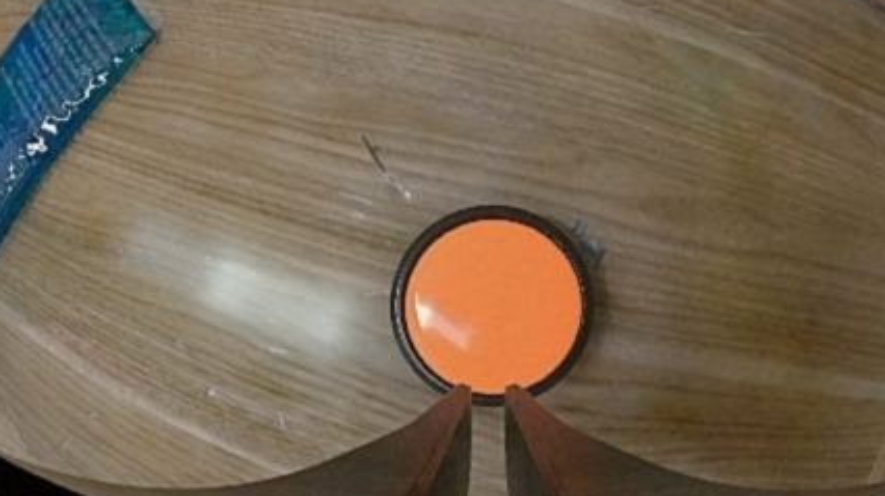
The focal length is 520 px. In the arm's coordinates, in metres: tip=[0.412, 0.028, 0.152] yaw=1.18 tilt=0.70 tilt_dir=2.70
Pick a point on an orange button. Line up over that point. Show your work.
Orange button: pixel (510, 295)
Going straight down, the gripper lands at: (476, 344)
Offset right in the image ≈ 0.014 m
Offset up in the image ≈ 0.020 m
Image right, in the arm's axes = (cos(yaw), sin(yaw)) = (cos(1.18), sin(1.18)) = (0.381, 0.925)
Image up, in the arm's axes = (-sin(yaw), cos(yaw)) = (-0.925, 0.381)
Move = offset right × image right + offset up × image up = 0.014 × (0.381, 0.925) + 0.020 × (-0.925, 0.381) = (-0.013, 0.021) m
Target = tip + move = (0.412, 0.028) + (-0.013, 0.021) = (0.399, 0.049) m
Distance to move = √((-0.013)² + 0.021²) = 0.025 m
Lined up before moving (within 0.02 m)? 0.025 ≥ 0.02, so no
